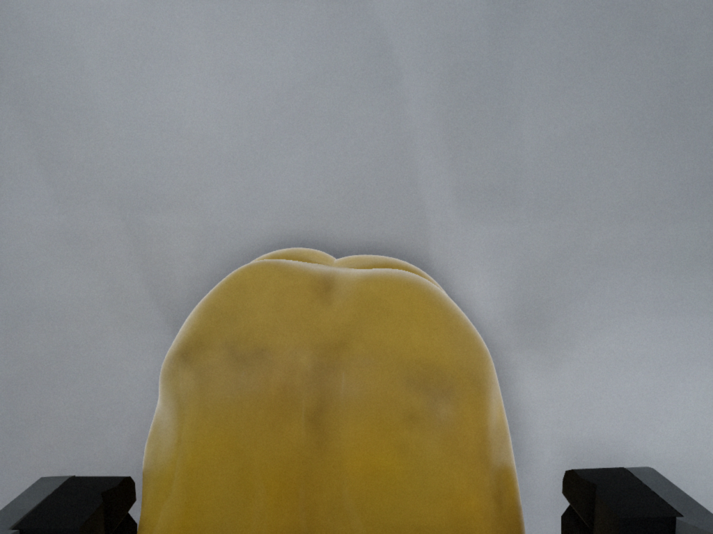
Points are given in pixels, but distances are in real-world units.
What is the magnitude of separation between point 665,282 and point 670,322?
0.45 inches

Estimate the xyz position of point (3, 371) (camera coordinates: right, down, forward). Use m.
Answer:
(-0.092, 0.027, 0.120)

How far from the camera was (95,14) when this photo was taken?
0.10m

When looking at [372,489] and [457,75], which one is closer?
[372,489]

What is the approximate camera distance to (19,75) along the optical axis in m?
0.10

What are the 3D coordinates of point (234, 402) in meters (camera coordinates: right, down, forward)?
(-0.016, 0.018, 0.062)

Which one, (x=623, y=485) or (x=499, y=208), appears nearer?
(x=623, y=485)

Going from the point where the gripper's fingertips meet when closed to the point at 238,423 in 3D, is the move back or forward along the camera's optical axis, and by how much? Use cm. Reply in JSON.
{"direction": "back", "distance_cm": 2.4}

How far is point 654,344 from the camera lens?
4.83 inches

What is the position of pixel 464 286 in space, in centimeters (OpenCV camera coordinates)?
(2.7, 0.5, 11.7)

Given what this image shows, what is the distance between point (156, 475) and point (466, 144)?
0.296 ft

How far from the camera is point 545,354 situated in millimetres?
123

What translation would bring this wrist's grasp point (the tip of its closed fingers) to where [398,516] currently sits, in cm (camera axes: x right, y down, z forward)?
(0.6, -1.1, -2.5)

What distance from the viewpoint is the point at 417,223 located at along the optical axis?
11.3cm

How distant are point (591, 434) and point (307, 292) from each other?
0.10 metres

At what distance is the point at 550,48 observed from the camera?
0.10 meters

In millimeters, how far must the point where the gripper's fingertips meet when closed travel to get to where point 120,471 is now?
79

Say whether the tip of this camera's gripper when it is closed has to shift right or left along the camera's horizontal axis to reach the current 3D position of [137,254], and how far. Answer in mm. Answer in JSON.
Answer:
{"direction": "left", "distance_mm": 53}

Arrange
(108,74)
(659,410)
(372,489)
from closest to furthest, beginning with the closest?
(372,489) → (108,74) → (659,410)

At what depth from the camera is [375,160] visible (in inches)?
4.28

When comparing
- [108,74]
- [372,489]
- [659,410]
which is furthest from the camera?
[659,410]

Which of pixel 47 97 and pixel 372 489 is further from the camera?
pixel 47 97

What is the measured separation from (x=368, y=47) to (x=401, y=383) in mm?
75

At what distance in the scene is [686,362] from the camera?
0.408ft

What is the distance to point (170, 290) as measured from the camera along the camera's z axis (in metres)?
0.12

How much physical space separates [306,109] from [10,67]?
0.213 feet
